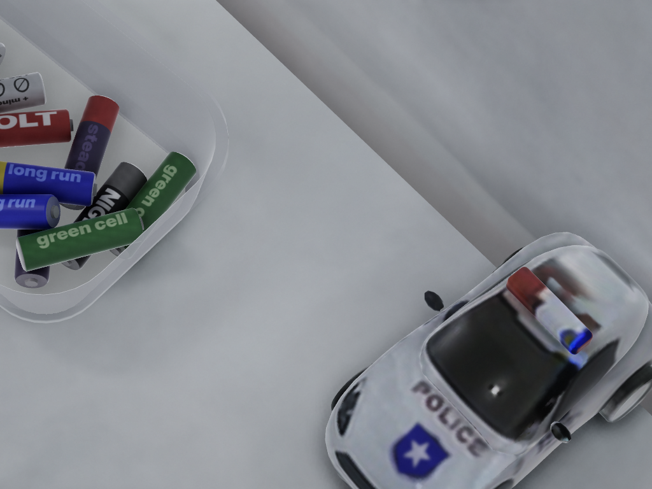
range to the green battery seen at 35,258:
34.4 inches
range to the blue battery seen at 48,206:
34.6 inches
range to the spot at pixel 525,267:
33.0 inches
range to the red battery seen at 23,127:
36.0 inches
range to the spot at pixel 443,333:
33.3 inches
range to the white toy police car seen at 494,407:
32.8 inches
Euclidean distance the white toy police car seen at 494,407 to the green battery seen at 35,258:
7.5 inches
